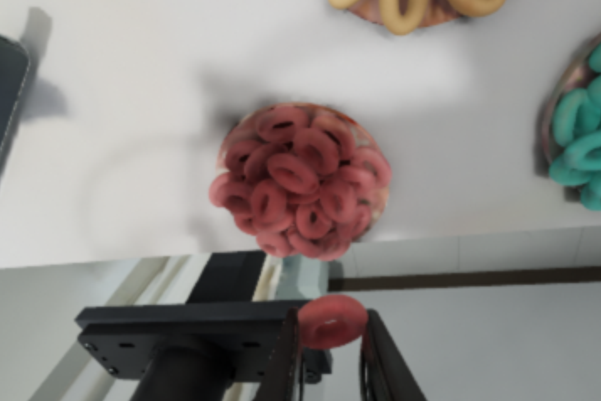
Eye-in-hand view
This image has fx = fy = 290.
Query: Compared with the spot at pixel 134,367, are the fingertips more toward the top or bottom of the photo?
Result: The fingertips are closer to the top edge than the spot at pixel 134,367.
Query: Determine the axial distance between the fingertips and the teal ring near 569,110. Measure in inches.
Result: About 2.2 in, forward only.
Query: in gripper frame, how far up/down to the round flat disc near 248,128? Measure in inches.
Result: Move 1.6 in up.
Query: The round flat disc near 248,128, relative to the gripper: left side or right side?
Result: left
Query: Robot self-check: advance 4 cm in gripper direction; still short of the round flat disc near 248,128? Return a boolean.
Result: True
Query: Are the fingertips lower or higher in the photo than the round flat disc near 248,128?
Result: The fingertips are lower in the photo.
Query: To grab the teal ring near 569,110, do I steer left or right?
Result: Right, judging by the image.
